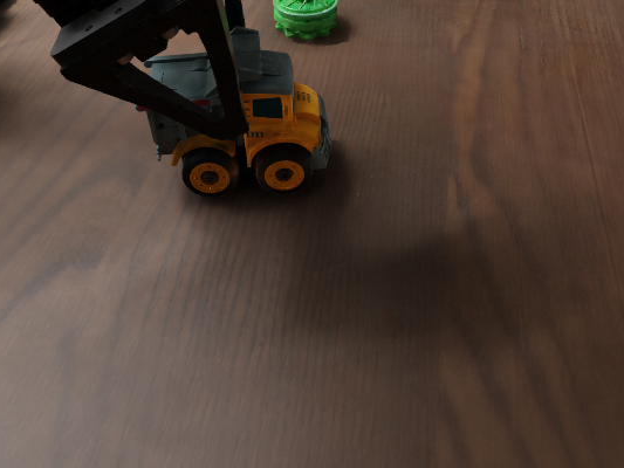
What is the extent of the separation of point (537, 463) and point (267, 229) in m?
0.172

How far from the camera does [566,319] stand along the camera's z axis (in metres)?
0.288

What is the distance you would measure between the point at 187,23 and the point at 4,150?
222 mm

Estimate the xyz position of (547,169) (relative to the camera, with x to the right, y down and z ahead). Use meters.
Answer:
(0.141, -0.039, 0.361)

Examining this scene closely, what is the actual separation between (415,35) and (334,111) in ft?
0.387

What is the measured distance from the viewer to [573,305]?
29.4cm

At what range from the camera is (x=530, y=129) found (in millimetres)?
386

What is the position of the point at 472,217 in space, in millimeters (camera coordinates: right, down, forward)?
(90, -10, 334)

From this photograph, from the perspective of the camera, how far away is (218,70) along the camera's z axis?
24.0 centimetres

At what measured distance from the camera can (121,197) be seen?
34.4 centimetres

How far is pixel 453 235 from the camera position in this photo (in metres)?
0.324

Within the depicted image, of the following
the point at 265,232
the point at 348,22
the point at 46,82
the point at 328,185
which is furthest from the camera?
the point at 348,22

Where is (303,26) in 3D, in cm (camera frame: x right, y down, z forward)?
(-0.6, -15.8, 45.0)

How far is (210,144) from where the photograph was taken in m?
0.318

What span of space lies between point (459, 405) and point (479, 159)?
0.166m

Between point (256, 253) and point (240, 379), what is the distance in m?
0.075

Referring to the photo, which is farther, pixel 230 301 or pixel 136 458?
pixel 230 301

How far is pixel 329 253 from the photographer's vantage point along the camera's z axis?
315 millimetres

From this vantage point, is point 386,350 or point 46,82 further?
point 46,82

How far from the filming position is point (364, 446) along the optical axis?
0.805 feet

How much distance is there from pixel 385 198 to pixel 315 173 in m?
0.046

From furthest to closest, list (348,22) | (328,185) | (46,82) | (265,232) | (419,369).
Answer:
(348,22)
(46,82)
(328,185)
(265,232)
(419,369)
